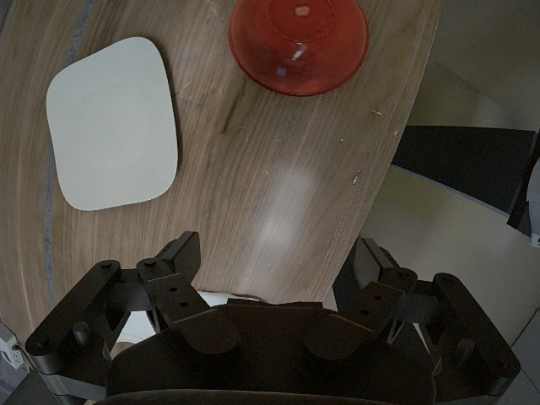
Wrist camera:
From the wrist camera's point of view, how high or low is pixel (209, 7) relative to the gripper's aim?
A: up 8.8 inches
B: down 8.8 inches

A

From the wrist camera's point of view, how high or low is the white dish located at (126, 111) relative to the gripper's aim?
A: down 3.8 inches
B: up 3.8 inches

B

From the wrist camera's point of view, how high or low is pixel (267, 134) relative to the gripper's aim?
A: up 2.3 inches
B: down 2.3 inches

A

From the wrist camera's point of view, how high or low is pixel (102, 132) relative to the gripper's aim?
A: down 2.8 inches
B: up 2.8 inches

B

What side-to-side motion aligns the claw with the white dish?
A: right 7.9 inches
B: left 7.9 inches

B

